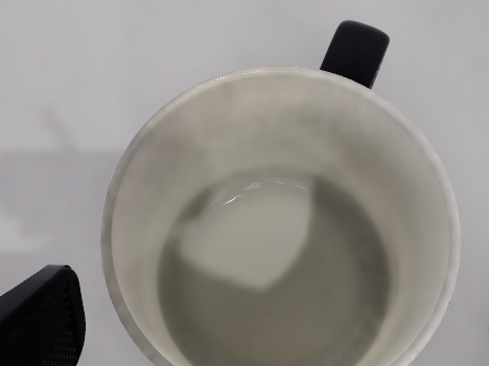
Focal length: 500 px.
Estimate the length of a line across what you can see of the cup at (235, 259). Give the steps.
Physical size ≈ 8.1 cm
Edges: (116, 311), (444, 169)
Size in pixels = √((444 - 116)² + (311 - 169)²) = 357 px
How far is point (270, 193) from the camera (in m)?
0.20
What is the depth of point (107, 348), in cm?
19.1
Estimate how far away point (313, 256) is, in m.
0.20
